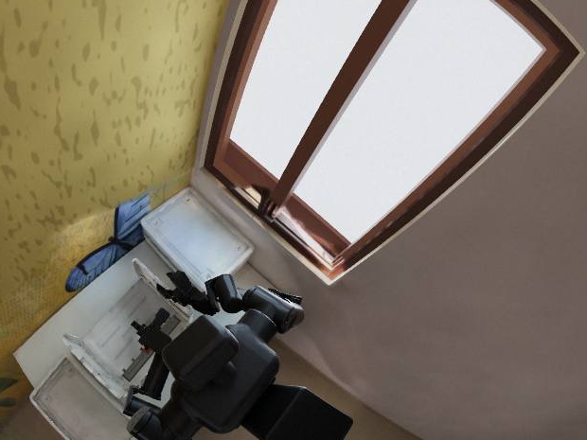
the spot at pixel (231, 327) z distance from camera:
59.0 centimetres.
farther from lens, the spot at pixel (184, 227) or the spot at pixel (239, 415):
The spot at pixel (184, 227).
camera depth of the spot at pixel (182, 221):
124.8 centimetres.
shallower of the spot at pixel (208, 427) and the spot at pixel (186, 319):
The spot at pixel (208, 427).
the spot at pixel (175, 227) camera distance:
121.8 centimetres.
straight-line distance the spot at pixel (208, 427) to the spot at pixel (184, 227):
96.5 centimetres.
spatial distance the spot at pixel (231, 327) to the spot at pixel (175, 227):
79.1 centimetres.
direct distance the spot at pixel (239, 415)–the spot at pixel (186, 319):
78.3 centimetres.
